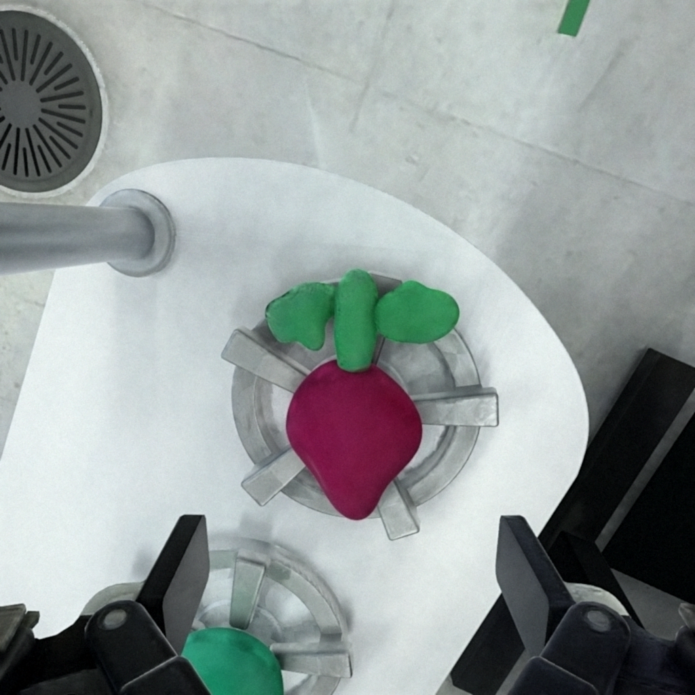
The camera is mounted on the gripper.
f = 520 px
* **distance the point at 467,567 to the pink plush beet at 325,425:** 14 centimeters
* **the pink plush beet at 325,425 distance to camera:** 22 centimeters
* **distance from the point at 645,524 to the point at 94,484:** 71 centimeters
* **the point at 554,693 observed depth:** 9 centimeters
* **camera range gap the point at 645,524 over the point at 467,567:** 41 centimeters
* **depth of the point at 81,628:** 11 centimeters
* **more distant of the point at 94,484 / the point at 39,71:** the point at 39,71
* **3D dist the point at 39,71 to the point at 655,377:** 90 centimeters
